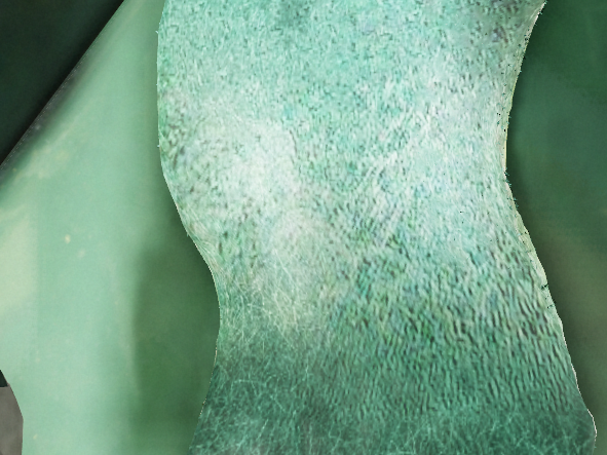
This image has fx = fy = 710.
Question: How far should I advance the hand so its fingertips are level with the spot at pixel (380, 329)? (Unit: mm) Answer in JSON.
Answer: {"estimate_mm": 16}

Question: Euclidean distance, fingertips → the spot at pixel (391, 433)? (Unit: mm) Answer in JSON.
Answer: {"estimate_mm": 19}

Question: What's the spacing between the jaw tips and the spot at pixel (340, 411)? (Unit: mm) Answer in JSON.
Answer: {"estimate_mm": 16}

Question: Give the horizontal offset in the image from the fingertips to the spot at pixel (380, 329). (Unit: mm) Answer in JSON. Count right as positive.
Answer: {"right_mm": 7}

